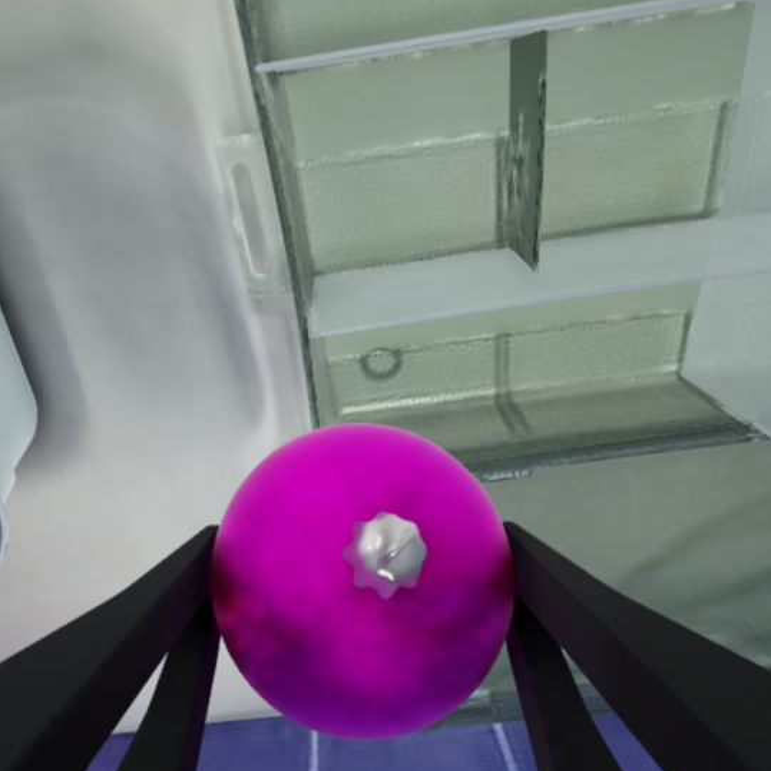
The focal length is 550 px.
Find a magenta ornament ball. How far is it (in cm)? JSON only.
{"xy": [307, 614], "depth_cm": 8.3}
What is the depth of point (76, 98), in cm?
17.4
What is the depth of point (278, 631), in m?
0.09
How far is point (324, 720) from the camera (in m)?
0.09
